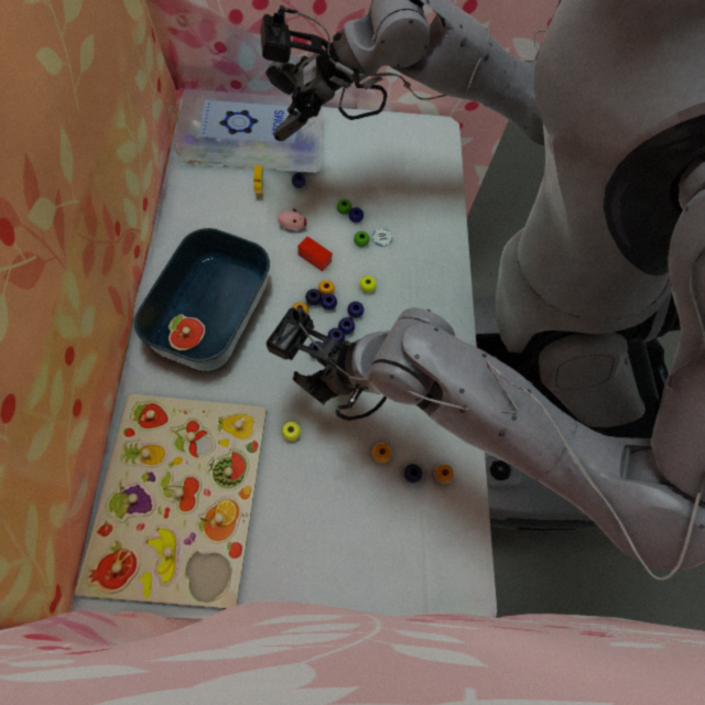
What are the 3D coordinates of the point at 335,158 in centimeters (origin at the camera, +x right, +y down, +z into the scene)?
(-3.6, -41.0, 112.8)

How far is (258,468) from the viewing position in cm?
84.6

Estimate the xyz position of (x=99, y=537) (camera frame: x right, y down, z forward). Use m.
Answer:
(-0.368, 0.269, 0.779)

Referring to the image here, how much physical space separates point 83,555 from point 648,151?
857mm

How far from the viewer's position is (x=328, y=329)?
0.958 m

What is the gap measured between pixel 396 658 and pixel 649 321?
79.6 cm

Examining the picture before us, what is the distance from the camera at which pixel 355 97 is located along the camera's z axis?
1.175m

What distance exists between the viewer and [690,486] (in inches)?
20.05

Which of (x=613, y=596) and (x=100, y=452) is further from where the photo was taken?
(x=613, y=596)

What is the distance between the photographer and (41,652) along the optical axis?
14.59 inches

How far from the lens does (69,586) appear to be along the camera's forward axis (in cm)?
73.2

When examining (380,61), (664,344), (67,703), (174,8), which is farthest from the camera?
(664,344)

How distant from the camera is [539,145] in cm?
222.1

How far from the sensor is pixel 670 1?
0.437m

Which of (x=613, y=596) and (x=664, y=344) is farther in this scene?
(x=664, y=344)

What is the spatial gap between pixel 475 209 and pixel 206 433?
1.546 metres

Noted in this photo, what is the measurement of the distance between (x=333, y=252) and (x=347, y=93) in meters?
0.398

